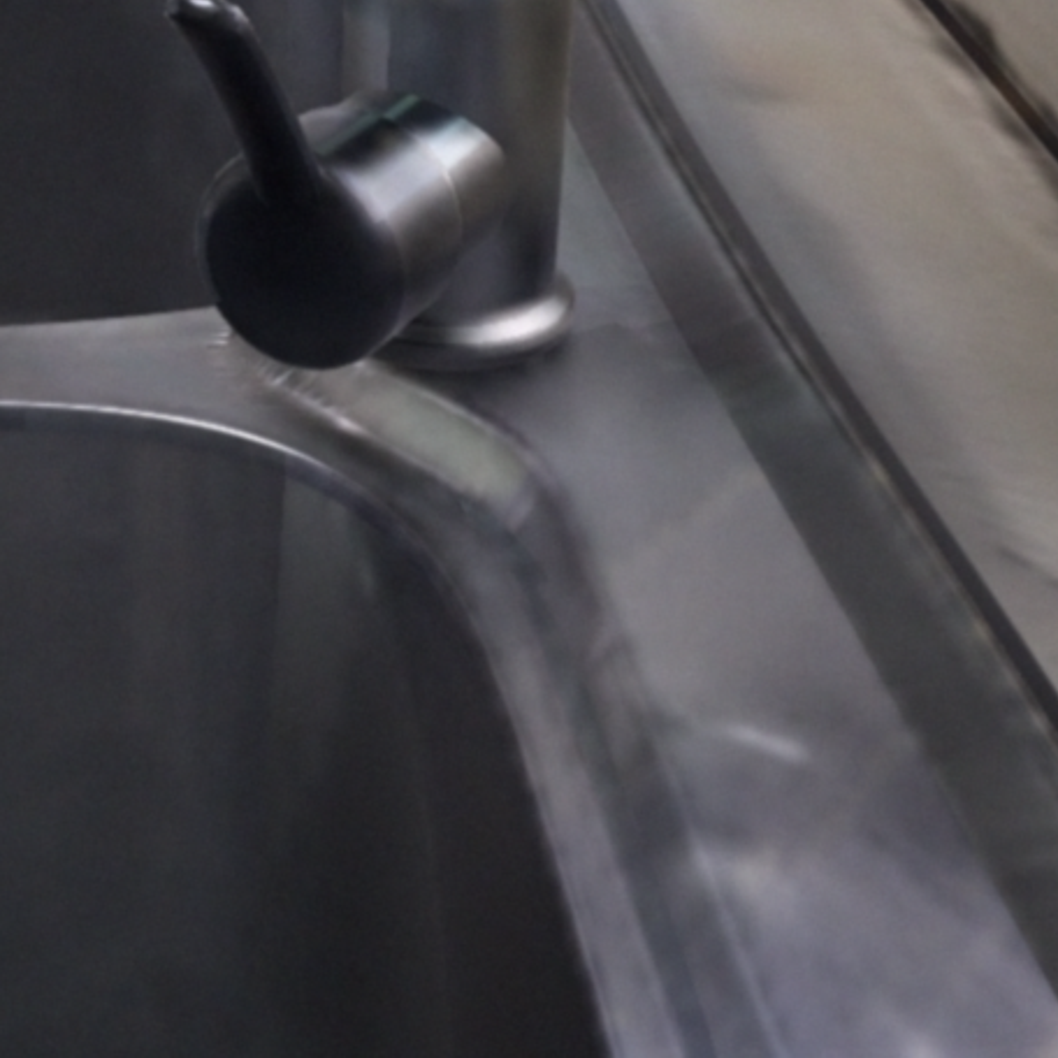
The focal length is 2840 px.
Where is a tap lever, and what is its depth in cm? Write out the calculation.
Position in the image: (332, 191)
Edge pixels: (204, 285), (334, 107)
Size in pixels = √((334 − 204)² + (285 − 107)²) = 220 px
Actual size ≈ 3.9 cm
Distance from the camera = focal length × actual size / size in pixels = 2840 × 3.9 / 220 = 50.3 cm
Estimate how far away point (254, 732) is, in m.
0.55
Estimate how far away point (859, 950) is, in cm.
37.9
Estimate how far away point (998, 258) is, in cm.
57.6
